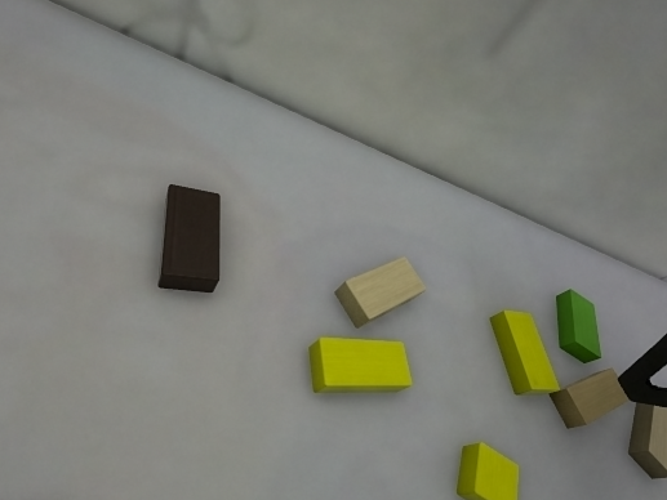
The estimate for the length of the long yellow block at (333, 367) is 5.6 cm.
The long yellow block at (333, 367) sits 20.6 cm from the camera.
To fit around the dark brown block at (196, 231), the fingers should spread 2.9 cm.
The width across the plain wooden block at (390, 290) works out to 2.8 cm.
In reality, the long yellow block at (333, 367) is 2.9 cm wide.
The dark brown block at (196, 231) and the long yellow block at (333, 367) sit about 10.1 cm from each other.
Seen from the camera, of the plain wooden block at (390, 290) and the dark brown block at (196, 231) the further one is the plain wooden block.
